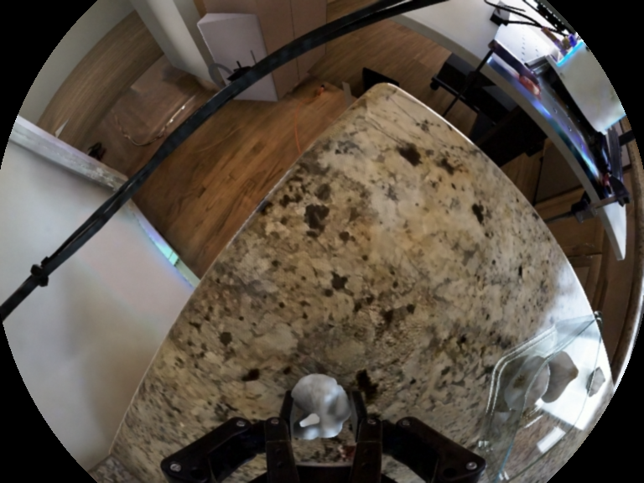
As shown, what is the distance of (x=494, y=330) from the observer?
6.02 inches

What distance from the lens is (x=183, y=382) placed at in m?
0.15

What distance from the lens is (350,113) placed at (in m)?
0.18

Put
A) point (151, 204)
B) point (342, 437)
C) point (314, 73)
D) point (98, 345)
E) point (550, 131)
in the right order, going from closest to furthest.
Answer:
point (342, 437) → point (550, 131) → point (98, 345) → point (151, 204) → point (314, 73)

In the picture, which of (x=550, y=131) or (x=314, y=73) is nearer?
(x=550, y=131)

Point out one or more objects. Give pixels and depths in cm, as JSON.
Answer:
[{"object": "white garlic bulb", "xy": [323, 422], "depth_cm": 11.3}, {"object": "clear container", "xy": [521, 363], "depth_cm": 11.0}]

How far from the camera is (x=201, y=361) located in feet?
0.49

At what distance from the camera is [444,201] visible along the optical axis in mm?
166

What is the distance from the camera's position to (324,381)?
0.13 metres

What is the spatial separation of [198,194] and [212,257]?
0.36 metres

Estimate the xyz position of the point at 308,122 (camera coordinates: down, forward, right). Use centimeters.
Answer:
(-66.7, 115.8, -7.8)

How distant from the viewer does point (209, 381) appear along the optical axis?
14.8 cm

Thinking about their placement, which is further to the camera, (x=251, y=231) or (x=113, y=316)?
(x=113, y=316)

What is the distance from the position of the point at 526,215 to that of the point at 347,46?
1.80 m

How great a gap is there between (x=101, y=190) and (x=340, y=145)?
1.46m

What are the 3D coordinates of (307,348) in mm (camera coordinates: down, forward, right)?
(78, 153, -11)

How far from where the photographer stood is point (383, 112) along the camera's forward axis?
0.18 metres

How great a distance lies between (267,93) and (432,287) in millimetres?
1360
